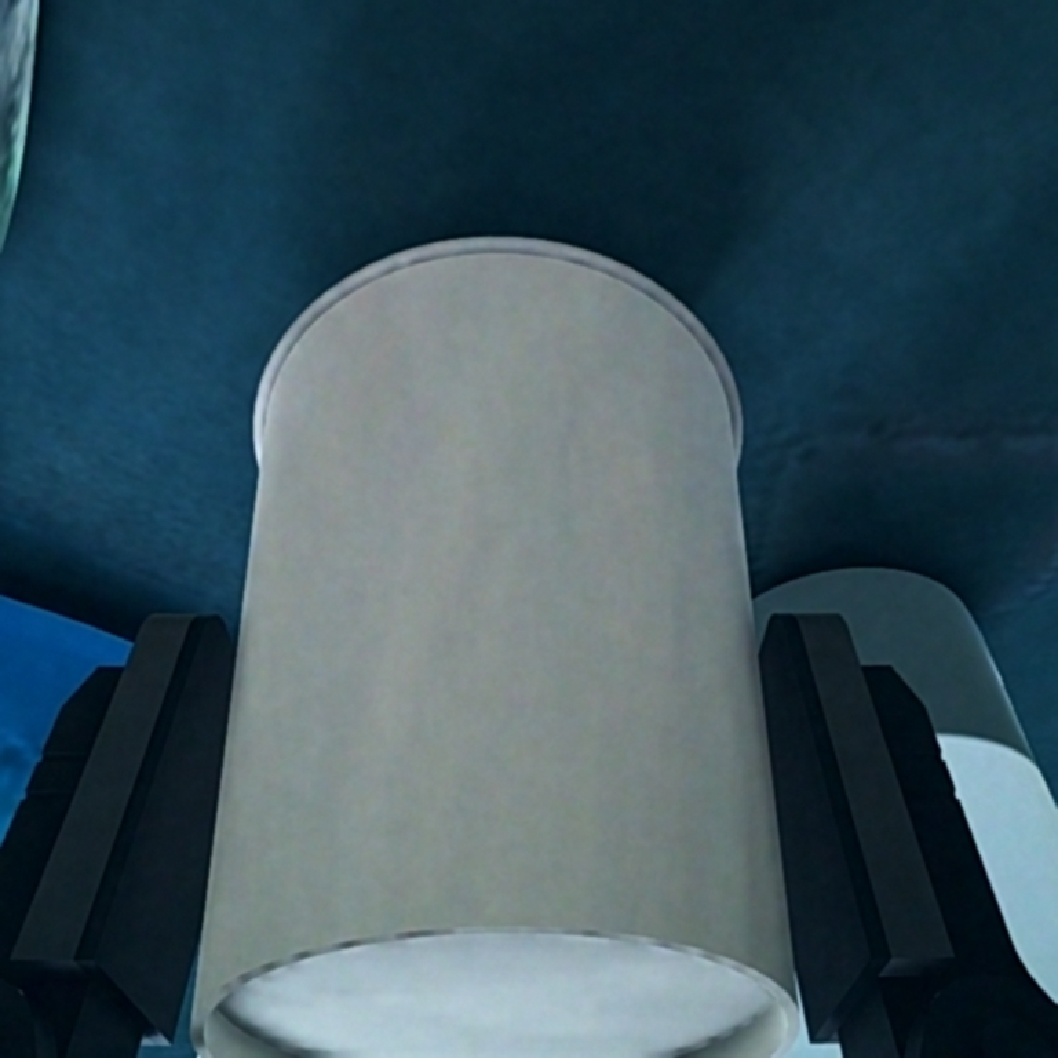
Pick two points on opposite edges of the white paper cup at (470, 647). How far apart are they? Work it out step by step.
True size ≈ 5.2 cm
Opposite edges: (236, 647), (757, 647)
Size in pixels = 757 - 236 = 521 px
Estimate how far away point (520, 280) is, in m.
0.109
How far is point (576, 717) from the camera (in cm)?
7.3
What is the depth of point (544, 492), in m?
0.088
